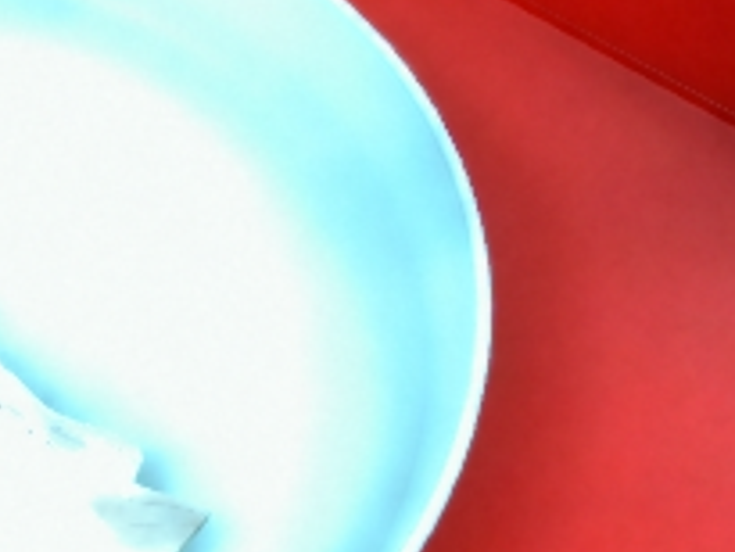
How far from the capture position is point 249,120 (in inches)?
13.12

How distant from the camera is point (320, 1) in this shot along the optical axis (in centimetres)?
32.4

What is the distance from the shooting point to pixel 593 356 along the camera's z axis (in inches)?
12.20

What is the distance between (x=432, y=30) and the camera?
354 mm

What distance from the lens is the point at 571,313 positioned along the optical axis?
1.033ft

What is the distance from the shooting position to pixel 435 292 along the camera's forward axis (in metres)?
0.299

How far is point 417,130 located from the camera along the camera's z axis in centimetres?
30.9

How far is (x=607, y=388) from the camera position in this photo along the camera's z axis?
0.306 meters

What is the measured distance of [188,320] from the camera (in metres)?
0.306
